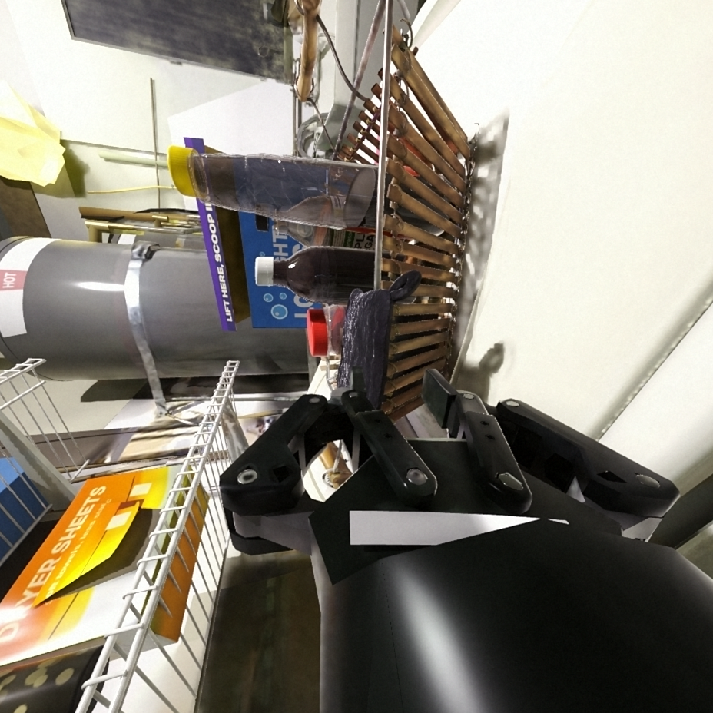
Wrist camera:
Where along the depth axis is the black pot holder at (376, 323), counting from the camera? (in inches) Its depth is about 6.9 in.
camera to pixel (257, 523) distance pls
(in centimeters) Estimated at 7.0 cm.
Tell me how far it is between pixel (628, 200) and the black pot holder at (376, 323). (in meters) The distance is about 0.131 m.
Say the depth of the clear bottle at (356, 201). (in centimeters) The depth is 22.5 cm.
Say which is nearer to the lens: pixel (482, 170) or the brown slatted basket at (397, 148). The brown slatted basket at (397, 148), I think.
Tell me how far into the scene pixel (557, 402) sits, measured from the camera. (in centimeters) Depth: 15.2 cm.
